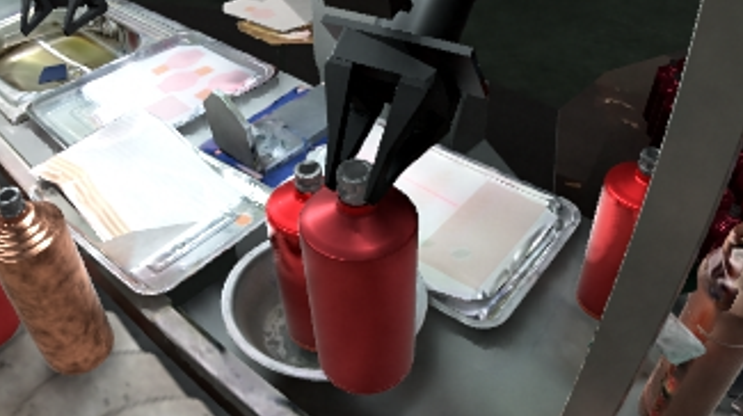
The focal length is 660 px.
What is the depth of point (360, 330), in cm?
44.5
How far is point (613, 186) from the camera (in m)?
0.618
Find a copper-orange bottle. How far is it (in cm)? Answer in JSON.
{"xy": [666, 405], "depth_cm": 53.9}
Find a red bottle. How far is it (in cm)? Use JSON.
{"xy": [353, 280], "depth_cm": 41.1}
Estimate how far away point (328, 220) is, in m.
0.416
